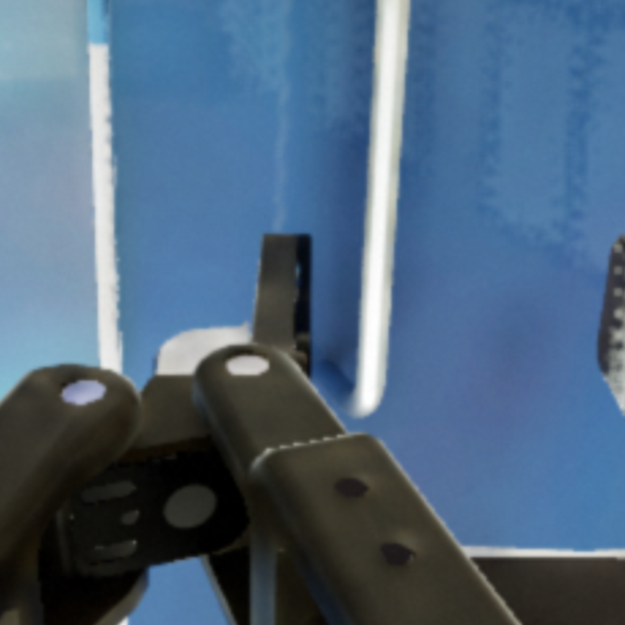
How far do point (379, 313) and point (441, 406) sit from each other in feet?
0.200

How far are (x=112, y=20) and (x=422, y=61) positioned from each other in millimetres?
71

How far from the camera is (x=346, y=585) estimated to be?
87 millimetres

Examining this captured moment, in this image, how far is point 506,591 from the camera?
97mm

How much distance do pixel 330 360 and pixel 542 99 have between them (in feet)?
0.262

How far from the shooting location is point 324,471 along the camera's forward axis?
0.099 m

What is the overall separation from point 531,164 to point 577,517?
109 mm

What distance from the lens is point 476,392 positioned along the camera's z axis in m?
0.295

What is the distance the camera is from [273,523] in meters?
0.101

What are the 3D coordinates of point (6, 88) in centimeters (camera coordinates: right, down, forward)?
(-6.1, -4.4, 21.9)

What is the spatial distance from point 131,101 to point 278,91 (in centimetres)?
3.3

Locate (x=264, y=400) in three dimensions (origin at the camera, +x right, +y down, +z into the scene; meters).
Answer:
(-0.005, 0.009, 0.117)

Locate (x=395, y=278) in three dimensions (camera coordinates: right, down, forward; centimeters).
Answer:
(2.0, -0.8, 27.2)

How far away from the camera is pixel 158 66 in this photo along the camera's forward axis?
23.1 cm

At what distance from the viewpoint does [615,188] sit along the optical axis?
0.288 meters

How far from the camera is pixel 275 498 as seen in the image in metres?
0.099

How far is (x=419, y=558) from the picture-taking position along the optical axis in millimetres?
90
